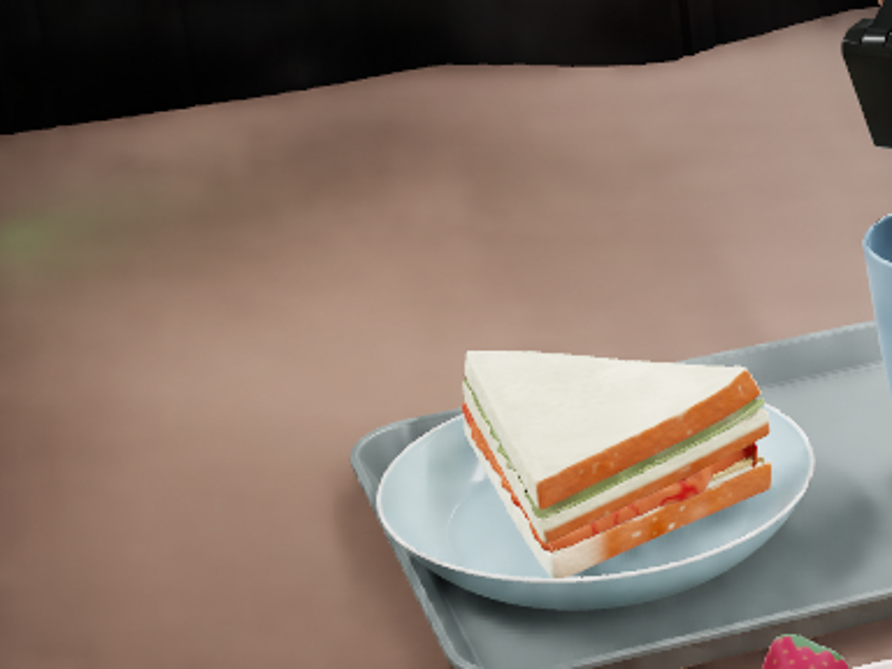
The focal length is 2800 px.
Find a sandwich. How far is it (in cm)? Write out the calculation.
Position in the image: (686, 440)
Edges: (483, 464), (770, 464)
Size in the image = 770 − 483 = 287 px
True size ≈ 12.1 cm
Depth = focal length × true size ÷ size in the image = 2800 × 12.1 ÷ 287 = 118.0 cm
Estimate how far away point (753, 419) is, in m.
1.16
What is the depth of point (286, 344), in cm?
142.0
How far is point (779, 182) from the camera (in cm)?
156.1
